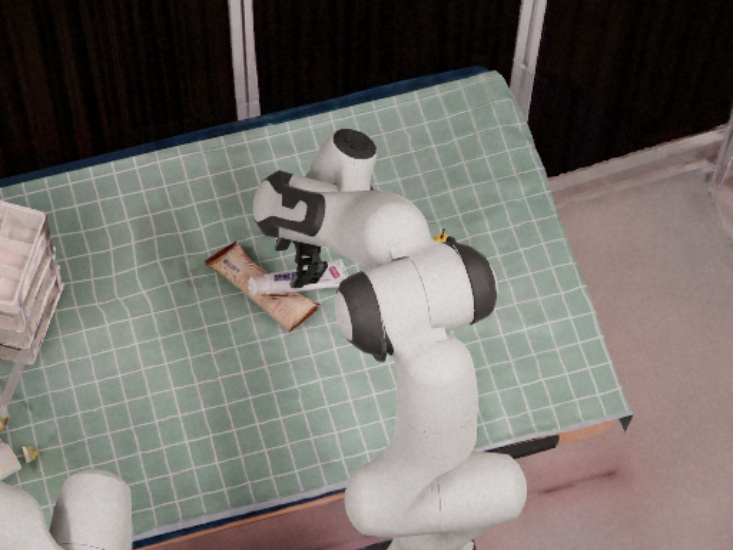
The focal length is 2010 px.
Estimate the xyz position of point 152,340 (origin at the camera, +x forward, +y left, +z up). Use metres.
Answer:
(3.328, 0.355, -0.108)

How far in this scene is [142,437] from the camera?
324.7 cm

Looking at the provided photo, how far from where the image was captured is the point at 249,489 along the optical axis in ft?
10.525

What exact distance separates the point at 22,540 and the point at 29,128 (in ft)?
3.588

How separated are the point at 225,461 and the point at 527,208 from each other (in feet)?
2.280

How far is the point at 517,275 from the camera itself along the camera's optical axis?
340.0 centimetres

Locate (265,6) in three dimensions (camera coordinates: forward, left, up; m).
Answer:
(3.523, 0.177, 0.472)

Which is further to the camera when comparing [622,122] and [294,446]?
[622,122]

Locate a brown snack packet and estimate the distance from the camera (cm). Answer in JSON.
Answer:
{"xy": [285, 304], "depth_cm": 333.2}

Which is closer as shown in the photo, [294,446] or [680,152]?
[294,446]

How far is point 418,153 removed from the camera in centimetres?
350.9

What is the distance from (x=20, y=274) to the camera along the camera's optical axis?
3.144 meters

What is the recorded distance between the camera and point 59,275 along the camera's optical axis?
3.321 m

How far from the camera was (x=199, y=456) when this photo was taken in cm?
323.4

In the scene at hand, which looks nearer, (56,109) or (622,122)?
(56,109)

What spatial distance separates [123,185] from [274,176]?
0.560m

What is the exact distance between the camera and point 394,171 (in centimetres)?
349.3

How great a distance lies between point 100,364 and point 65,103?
1.697ft
